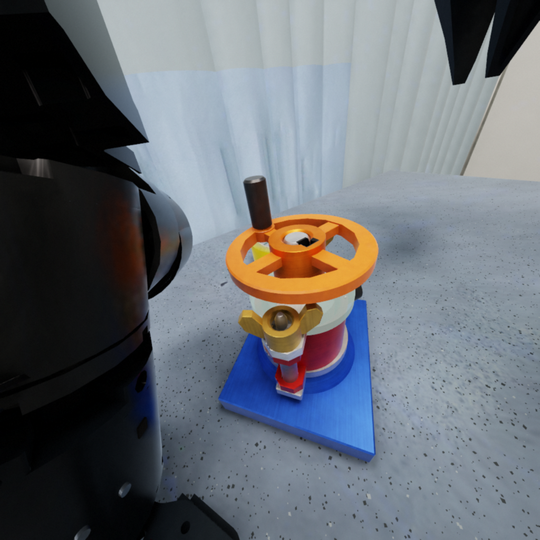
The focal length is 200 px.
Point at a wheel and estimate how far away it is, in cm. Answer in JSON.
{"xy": [289, 264], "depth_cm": 11.9}
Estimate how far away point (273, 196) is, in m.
0.56
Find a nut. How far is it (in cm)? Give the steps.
Location: (259, 328)
Edge pixels: (246, 331), (315, 326)
Size in the image = sqrt((315 - 246)^2 + (331 - 326)^2) = 69 px
Physical size: about 3.9 cm
Distance = focal length * physical size / size in the image = 200 * 3.9 / 69 = 11.3 cm
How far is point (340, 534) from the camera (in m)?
0.12
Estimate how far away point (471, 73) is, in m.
0.79
